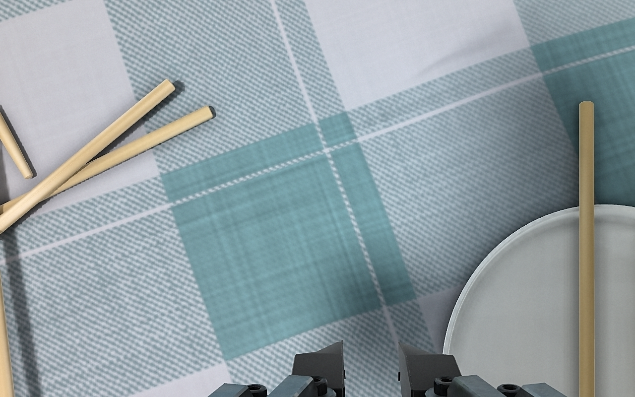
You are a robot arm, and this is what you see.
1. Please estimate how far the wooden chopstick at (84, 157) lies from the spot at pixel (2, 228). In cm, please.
Around 3.7 cm.
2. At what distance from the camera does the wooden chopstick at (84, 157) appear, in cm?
It's 26.6 cm away.
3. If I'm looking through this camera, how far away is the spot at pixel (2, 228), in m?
That's 0.263 m.
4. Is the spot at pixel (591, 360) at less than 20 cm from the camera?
nope
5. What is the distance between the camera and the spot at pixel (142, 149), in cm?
Estimated at 27.4 cm.
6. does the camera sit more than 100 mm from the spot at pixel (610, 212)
yep
